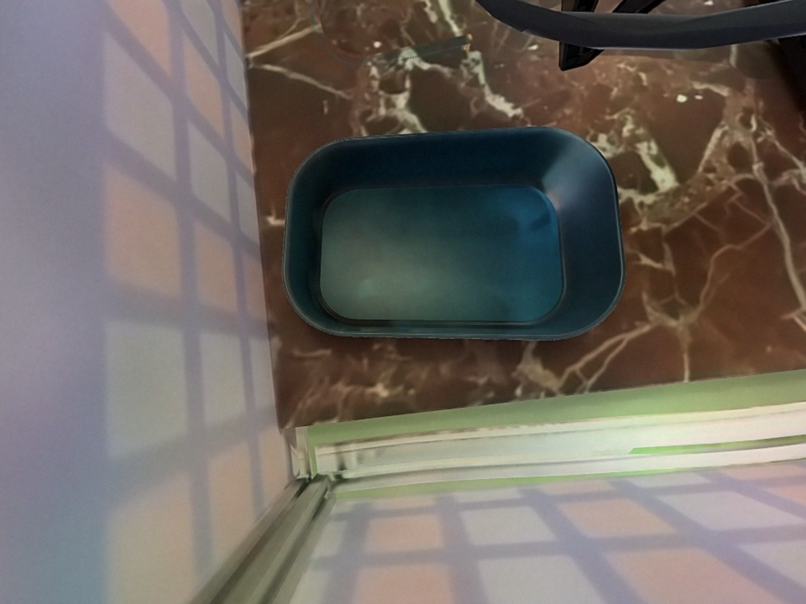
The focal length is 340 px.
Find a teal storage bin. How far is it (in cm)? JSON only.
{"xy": [413, 203], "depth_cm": 31.9}
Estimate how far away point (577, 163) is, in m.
0.269
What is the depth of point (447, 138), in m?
0.274
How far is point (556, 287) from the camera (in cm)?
29.0
